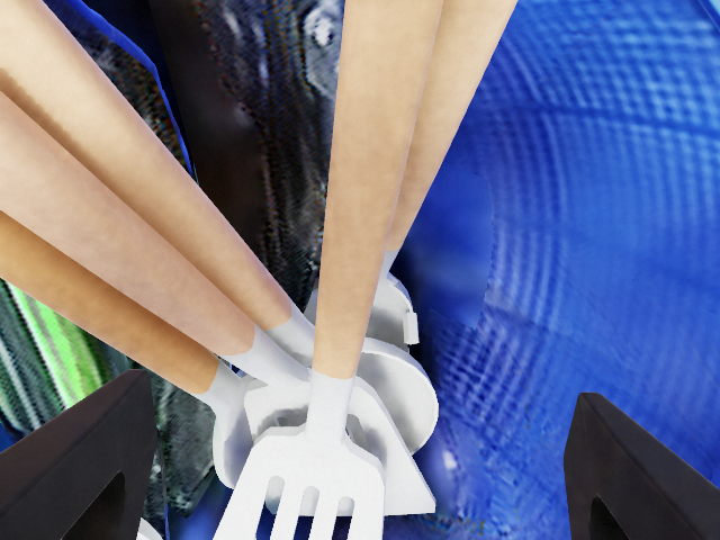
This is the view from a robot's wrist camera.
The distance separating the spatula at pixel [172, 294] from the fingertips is 82 mm.
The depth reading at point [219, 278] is 205 mm.
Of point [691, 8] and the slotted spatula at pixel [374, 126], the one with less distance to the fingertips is the slotted spatula at pixel [374, 126].
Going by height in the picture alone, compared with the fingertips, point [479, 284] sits higher.
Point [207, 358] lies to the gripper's left.
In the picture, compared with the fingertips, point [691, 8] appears higher.
